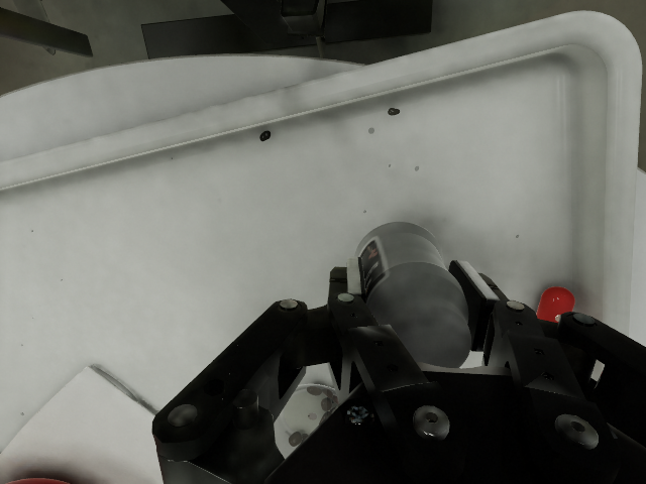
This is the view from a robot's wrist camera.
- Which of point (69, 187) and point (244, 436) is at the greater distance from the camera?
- point (69, 187)
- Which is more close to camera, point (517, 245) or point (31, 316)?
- point (517, 245)
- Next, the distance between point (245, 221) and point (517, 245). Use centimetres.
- 16.0cm
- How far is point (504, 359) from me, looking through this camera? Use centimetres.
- 9.9cm
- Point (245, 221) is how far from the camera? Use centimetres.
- 21.8cm
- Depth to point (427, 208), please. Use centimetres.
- 21.1cm
